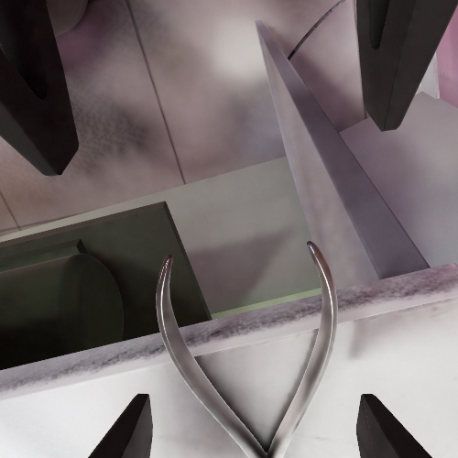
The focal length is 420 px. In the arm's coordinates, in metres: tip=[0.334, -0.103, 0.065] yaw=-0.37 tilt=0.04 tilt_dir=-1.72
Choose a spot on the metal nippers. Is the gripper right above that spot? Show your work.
Metal nippers: pixel (202, 389)
Where the gripper would land: (252, 365)
Offset right in the image ≈ -0.013 m
Offset up in the image ≈ -0.002 m
Image right, in the arm's axes = (cos(yaw), sin(yaw)) = (cos(-0.37), sin(-0.37)) = (0.932, -0.362)
Image up, in the arm's axes = (-sin(yaw), cos(yaw)) = (0.362, 0.932)
Move = offset right * image right + offset up * image up = -0.013 * (0.932, -0.362) + (-0.002) * (0.362, 0.932) = (-0.013, 0.003) m
Target = tip + move = (0.334, -0.103) + (-0.013, 0.003) = (0.321, -0.100) m
Distance to move = sqrt((-0.013)^2 + 0.003^2) = 0.013 m
Lined up (within 0.02 m)? 0.013 < 0.02, so yes
